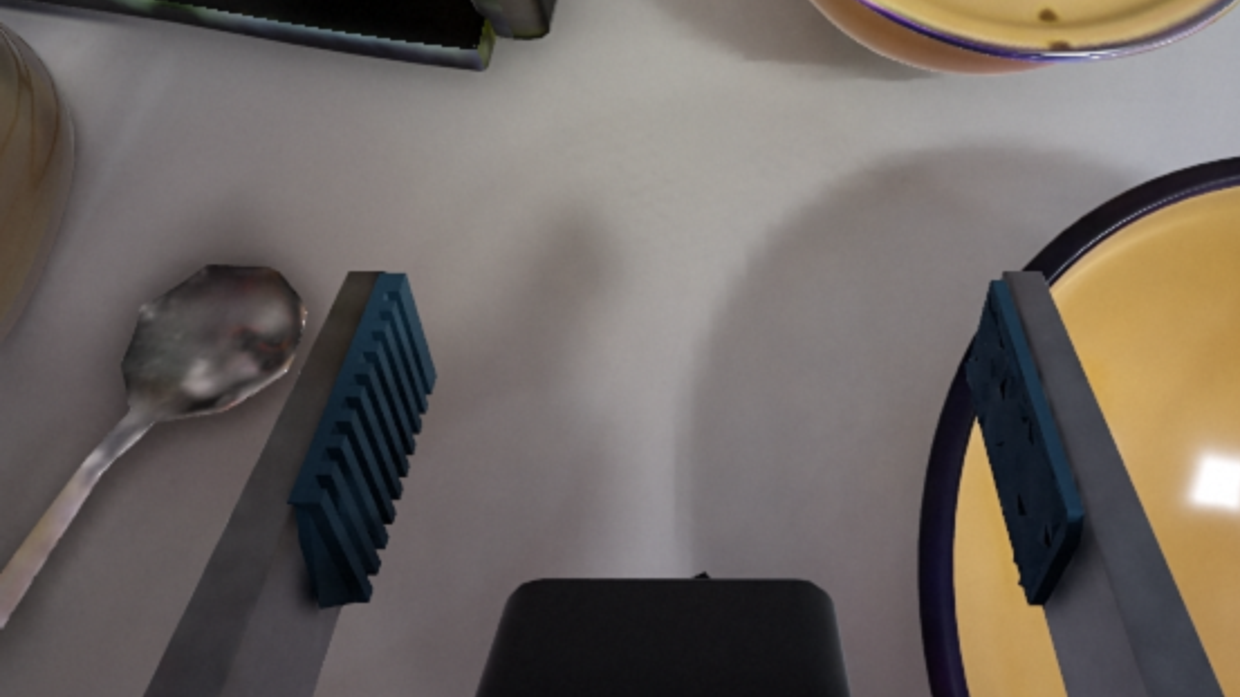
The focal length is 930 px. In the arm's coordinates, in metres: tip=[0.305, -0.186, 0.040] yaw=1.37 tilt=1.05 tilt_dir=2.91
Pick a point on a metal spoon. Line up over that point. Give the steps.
Metal spoon: pixel (229, 339)
Where the gripper would land: (683, 430)
Error right in the image ≈ -0.132 m
Error up in the image ≈ 0.025 m
Image right, in the arm's axes = (cos(yaw), sin(yaw)) = (cos(1.37), sin(1.37)) = (0.199, 0.980)
Image up, in the arm's axes = (-sin(yaw), cos(yaw)) = (-0.980, 0.199)
Move = error right × image right + error up × image up = -0.132 × (0.199, 0.980) + 0.025 × (-0.980, 0.199) = (-0.051, -0.124) m
Target = tip + move = (0.305, -0.186) + (-0.051, -0.124) = (0.254, -0.310) m
Length of the move = √((-0.051)² + (-0.124)²) = 0.134 m
Lined up before moving (within 0.02 m)? 0.134 ≥ 0.02, so no
